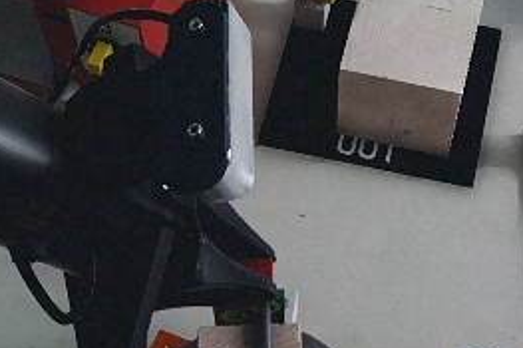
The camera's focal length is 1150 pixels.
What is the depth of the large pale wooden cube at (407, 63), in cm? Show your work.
True size ≈ 7.8 cm
Opposite edges: (344, 50), (465, 76)
Size in the image = √((465 - 344)² + (76 - 50)²) = 124 px
Distance from the camera = focal length · true size / size in the image = 1150 · 7.8 / 124 = 72.3 cm
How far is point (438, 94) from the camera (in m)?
0.72
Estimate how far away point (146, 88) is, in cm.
41.4
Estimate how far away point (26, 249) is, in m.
0.42
